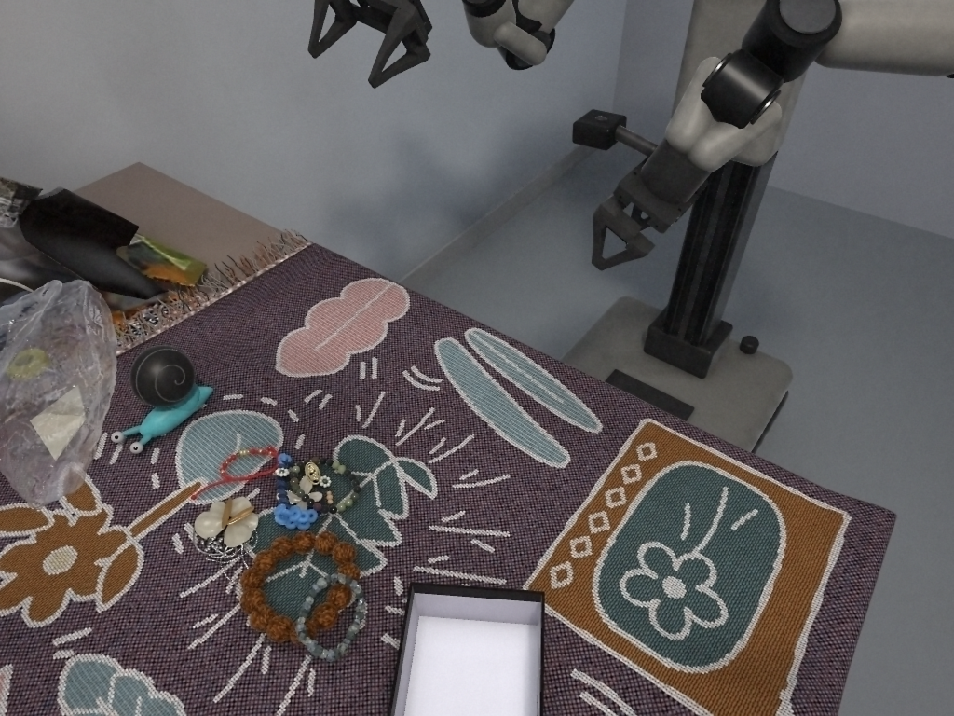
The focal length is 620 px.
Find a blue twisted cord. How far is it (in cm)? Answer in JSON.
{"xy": [293, 512], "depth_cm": 56.7}
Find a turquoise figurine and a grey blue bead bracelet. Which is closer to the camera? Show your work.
Turquoise figurine: at (169, 386), depth ~ 61.7 cm
Grey blue bead bracelet: at (358, 613), depth ~ 51.3 cm
Depths: 51.3 < 61.7
Answer: grey blue bead bracelet
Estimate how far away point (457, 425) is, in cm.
66.0
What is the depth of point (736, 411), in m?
1.370
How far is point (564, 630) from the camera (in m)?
0.507
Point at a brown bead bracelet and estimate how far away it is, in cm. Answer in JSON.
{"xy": [305, 544], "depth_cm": 54.7}
